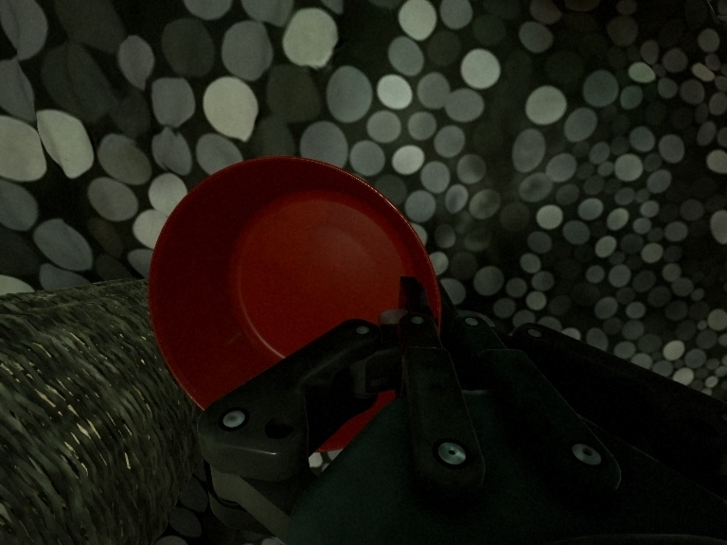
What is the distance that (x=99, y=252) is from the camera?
37.4cm

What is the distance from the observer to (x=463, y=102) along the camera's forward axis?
308mm

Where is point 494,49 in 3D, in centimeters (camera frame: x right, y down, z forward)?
(10.2, -17.4, 30.0)

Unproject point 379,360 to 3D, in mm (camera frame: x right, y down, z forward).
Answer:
(5, 26, 116)

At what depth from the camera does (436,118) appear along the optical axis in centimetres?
31.0

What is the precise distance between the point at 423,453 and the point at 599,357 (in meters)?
0.069

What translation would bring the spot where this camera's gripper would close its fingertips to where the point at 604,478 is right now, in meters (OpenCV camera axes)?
(0.018, 0.025, -0.104)

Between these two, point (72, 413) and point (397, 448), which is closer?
point (397, 448)

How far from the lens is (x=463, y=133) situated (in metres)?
0.314

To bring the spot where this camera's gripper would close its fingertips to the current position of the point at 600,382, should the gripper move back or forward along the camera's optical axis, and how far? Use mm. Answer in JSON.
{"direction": "back", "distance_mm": 66}

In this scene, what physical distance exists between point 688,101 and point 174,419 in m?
0.459

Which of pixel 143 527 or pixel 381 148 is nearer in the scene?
pixel 143 527

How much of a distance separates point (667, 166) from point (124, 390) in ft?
1.424

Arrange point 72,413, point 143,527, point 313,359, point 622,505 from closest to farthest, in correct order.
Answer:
point 622,505 → point 313,359 → point 72,413 → point 143,527

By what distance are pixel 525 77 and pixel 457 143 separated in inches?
2.79

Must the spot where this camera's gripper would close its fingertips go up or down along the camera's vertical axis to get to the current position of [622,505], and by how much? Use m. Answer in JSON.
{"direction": "down", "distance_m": 0.031}

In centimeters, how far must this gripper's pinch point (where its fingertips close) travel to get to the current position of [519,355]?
7.3

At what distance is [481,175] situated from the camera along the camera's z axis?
33.2cm

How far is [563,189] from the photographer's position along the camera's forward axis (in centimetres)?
33.3

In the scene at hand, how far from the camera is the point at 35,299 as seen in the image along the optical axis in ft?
0.866

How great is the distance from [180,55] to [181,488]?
33.1 centimetres

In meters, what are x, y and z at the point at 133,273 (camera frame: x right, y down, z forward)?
(-0.226, 0.001, 0.379)

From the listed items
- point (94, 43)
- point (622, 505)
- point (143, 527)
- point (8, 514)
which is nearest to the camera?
point (622, 505)

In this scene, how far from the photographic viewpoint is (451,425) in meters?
0.076

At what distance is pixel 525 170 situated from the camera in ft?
1.077

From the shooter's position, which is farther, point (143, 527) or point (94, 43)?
point (94, 43)

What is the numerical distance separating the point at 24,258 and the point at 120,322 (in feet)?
0.617
